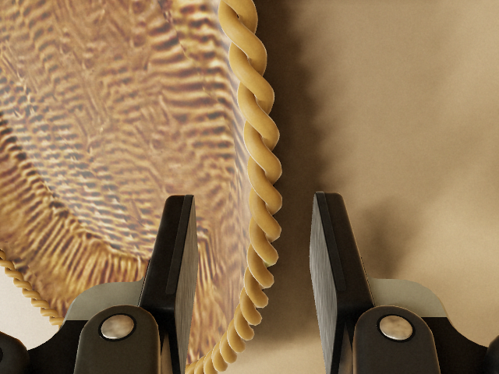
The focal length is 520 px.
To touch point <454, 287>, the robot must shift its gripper 6 centimetres right, 3 centimetres down and 1 centimetre forward.
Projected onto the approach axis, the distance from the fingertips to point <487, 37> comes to 1 centimetre.
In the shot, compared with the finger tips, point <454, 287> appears lower.
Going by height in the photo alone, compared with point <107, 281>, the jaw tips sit higher.
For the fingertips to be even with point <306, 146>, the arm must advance 4 centimetres.
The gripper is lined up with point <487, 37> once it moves 5 centimetres right and 4 centimetres up.
